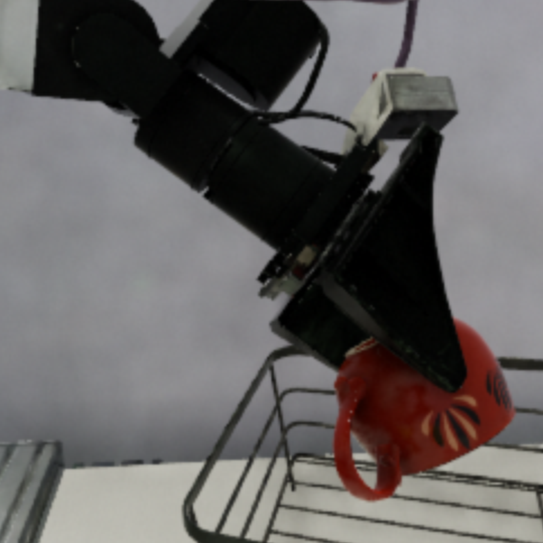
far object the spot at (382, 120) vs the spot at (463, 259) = the spot at (463, 259)
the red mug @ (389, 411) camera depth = 33.7 centimetres
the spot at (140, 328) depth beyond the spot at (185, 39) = 32.3 centimetres
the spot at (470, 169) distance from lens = 63.9 centimetres
